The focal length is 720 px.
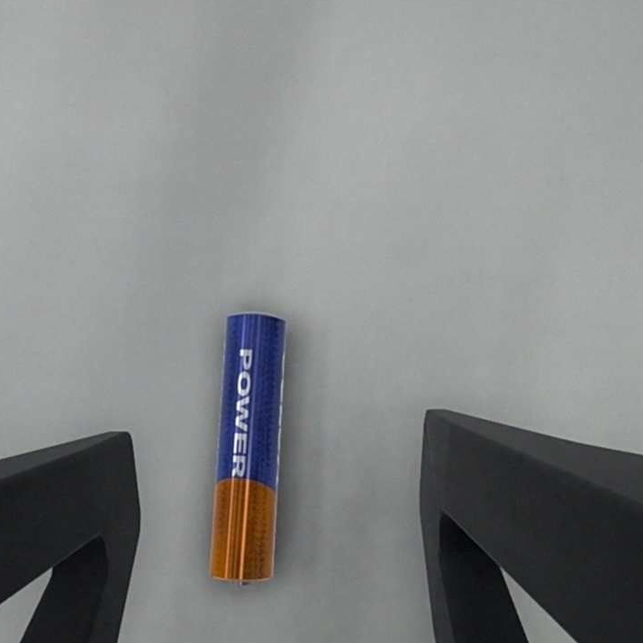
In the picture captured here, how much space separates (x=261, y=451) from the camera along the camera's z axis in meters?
0.115

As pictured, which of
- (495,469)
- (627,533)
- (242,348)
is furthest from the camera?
(242,348)

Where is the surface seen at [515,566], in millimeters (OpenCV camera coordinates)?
(14, 18, 51)

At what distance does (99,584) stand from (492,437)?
46 millimetres

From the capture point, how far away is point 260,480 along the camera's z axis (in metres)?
0.114

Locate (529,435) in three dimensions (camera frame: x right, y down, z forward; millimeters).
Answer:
(18, 10, 61)

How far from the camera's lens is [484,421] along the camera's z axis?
0.236ft

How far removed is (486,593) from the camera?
7.3 cm

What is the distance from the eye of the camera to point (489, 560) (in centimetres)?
7.6

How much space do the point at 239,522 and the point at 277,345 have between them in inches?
1.16

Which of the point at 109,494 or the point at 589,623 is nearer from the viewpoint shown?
the point at 589,623

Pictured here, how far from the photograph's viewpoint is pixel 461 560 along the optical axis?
7.6 centimetres

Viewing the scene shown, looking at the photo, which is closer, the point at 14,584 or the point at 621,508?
the point at 621,508

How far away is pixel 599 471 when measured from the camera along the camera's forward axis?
0.043 meters

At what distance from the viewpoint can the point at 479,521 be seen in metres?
0.061

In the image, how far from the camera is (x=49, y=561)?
6.3cm

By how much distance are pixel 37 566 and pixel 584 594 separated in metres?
0.045

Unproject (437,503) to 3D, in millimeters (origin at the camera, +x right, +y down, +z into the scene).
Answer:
(13, 20, 78)

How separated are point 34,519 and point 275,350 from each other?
0.063 metres

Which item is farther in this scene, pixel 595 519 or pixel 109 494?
pixel 109 494

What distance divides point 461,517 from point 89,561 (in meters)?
0.041

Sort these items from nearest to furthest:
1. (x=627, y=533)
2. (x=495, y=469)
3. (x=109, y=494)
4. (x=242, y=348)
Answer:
1. (x=627, y=533)
2. (x=495, y=469)
3. (x=109, y=494)
4. (x=242, y=348)
